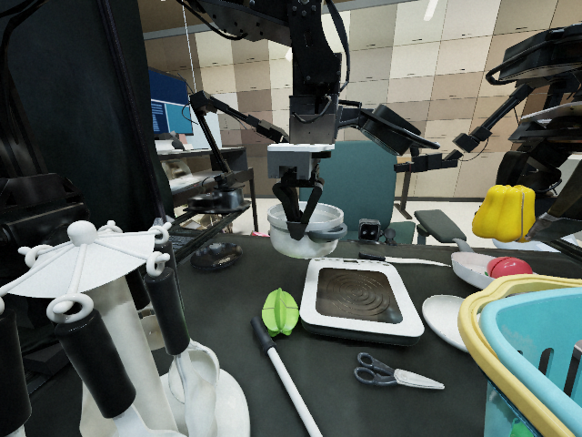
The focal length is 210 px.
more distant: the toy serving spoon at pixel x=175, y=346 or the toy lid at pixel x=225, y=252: toy lid
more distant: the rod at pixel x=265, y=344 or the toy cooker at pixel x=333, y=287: toy cooker
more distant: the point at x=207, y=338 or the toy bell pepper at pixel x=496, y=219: point at x=207, y=338
